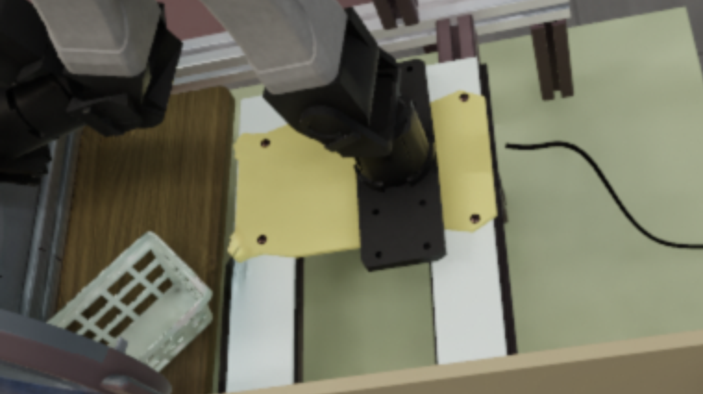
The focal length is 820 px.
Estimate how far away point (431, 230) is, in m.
0.666
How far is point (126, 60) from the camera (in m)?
0.554
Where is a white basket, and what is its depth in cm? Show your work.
Pixel: (172, 311)
Edge pixels: (98, 273), (175, 356)
Apparent size = sqrt((175 - 98)**2 + (356 - 273)**2) = 113 px
Actual size ~ 10.5 cm
Depth = focal length * actual size / apparent size = 820 * 10.5 / 113 = 76.2 cm
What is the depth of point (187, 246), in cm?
85.0
